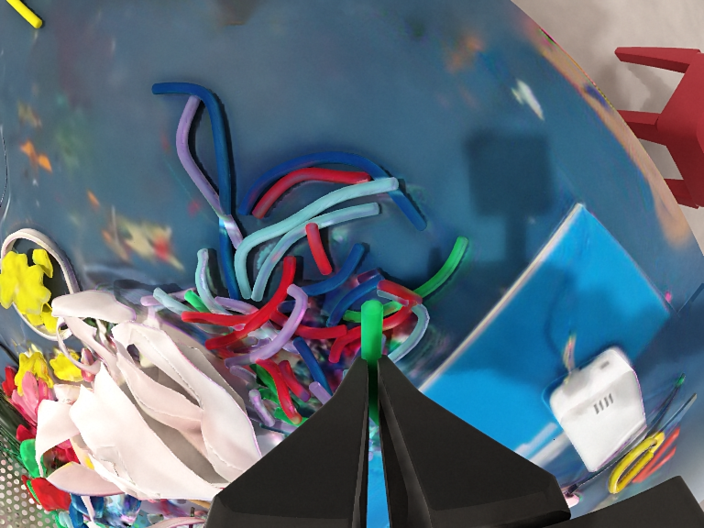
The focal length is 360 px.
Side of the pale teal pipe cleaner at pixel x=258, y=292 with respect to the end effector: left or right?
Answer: left
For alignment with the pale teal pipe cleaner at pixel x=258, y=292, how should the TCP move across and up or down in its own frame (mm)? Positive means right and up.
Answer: [-59, -16]
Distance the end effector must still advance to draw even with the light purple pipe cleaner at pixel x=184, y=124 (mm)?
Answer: 83
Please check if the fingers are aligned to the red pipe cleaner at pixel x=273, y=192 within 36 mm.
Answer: no
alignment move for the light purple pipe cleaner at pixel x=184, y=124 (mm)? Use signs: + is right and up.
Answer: [-91, +79]
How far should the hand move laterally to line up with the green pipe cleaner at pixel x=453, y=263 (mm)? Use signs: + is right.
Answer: +48
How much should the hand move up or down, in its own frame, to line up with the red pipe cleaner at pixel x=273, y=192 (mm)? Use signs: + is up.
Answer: +41
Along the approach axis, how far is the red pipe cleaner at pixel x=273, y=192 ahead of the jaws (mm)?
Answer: 83
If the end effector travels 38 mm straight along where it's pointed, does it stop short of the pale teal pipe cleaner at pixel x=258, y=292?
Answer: yes
